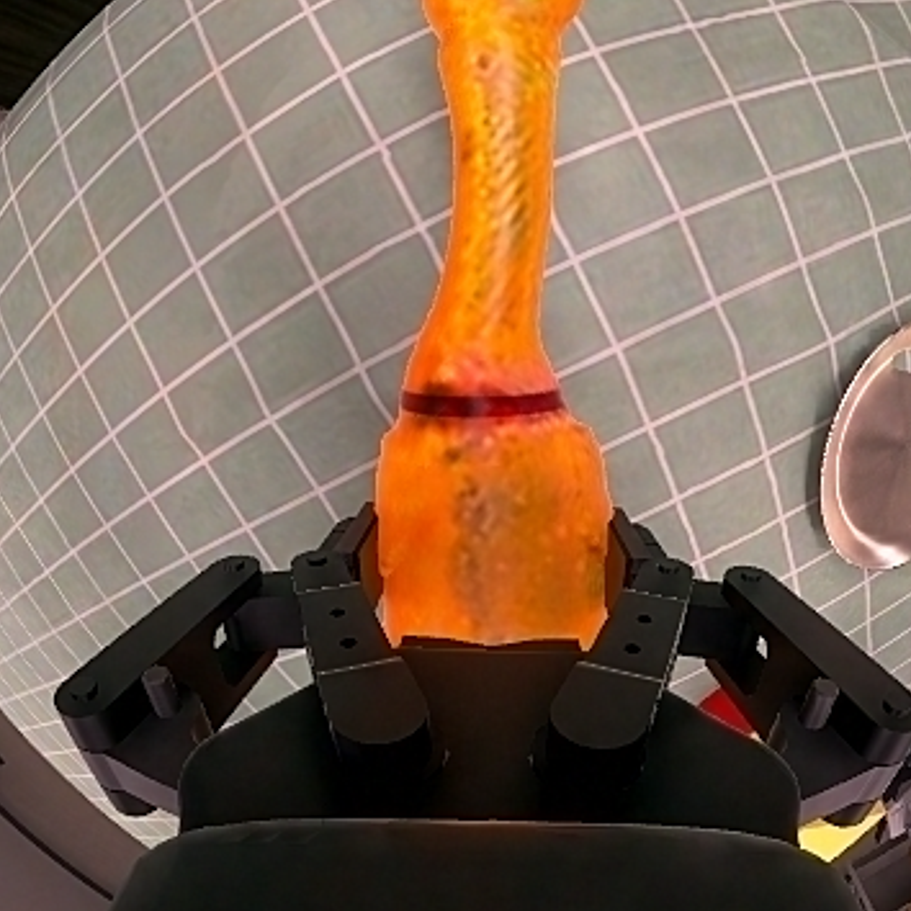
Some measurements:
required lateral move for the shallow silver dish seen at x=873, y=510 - Right.
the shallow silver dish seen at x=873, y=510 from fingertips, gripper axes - Right by 0.205 m, down by 0.029 m, forward by 0.070 m.
